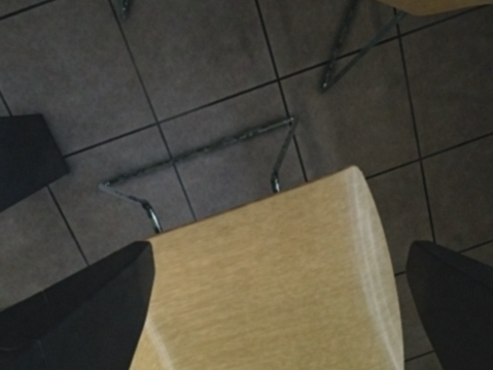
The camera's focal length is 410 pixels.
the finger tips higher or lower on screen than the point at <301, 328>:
Higher
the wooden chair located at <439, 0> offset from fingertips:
Right: 18 centimeters; up: 8 centimeters; forward: 39 centimeters
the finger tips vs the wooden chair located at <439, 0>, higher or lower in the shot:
Lower
